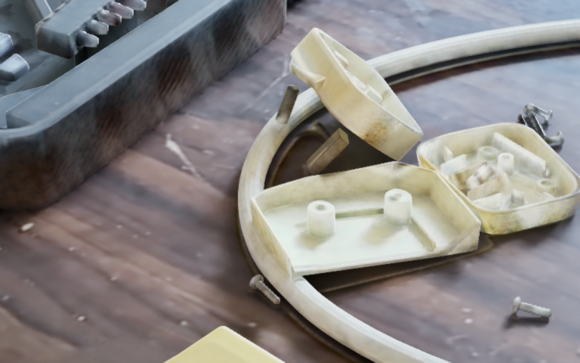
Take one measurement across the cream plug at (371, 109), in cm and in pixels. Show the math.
Physical span ≈ 5.2 cm
Endpoints: (302, 40), (410, 149)
Span in pixels = √((410 - 302)² + (149 - 40)²) = 153 px
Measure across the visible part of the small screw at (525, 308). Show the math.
Physical span ≈ 1.1 cm
Endpoints: (513, 303), (546, 317)
Span in pixels = √((546 - 513)² + (317 - 303)²) = 36 px
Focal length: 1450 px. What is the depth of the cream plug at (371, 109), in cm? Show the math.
Distance = focal length × physical span / span in pixels = 1450 × 5.2 / 153 = 49.3 cm
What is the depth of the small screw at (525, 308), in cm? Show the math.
Distance = focal length × physical span / span in pixels = 1450 × 1.1 / 36 = 44.3 cm
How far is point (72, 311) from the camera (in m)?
0.435
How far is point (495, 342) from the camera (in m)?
0.416
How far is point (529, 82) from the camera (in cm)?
53.7
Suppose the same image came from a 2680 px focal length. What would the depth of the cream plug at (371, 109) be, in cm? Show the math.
Distance = focal length × physical span / span in pixels = 2680 × 5.2 / 153 = 91.1 cm
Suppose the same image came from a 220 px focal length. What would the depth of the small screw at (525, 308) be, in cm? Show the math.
Distance = focal length × physical span / span in pixels = 220 × 1.1 / 36 = 6.7 cm
